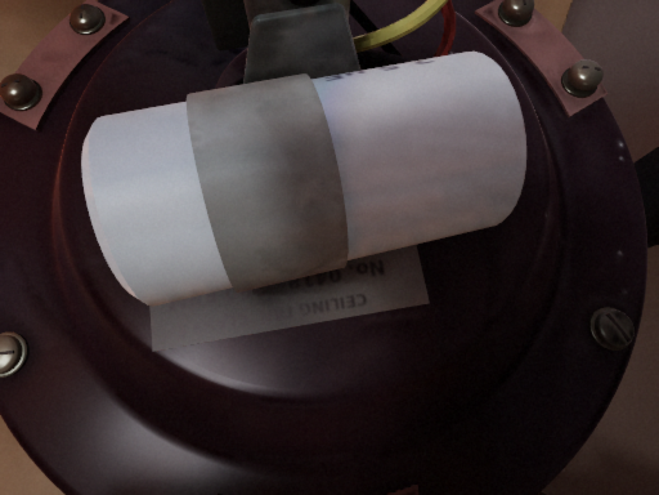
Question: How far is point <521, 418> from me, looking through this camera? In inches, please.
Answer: Looks like 3.9 in.

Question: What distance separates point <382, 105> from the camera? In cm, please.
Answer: Its depth is about 4.9 cm.

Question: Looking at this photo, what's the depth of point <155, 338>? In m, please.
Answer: Somewhere near 0.084 m.

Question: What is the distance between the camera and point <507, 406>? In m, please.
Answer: The camera is 0.099 m from point <507, 406>.

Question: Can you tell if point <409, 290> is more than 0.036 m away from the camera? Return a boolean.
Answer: true

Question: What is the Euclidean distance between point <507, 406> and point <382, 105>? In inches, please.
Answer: Looks like 3.2 in.

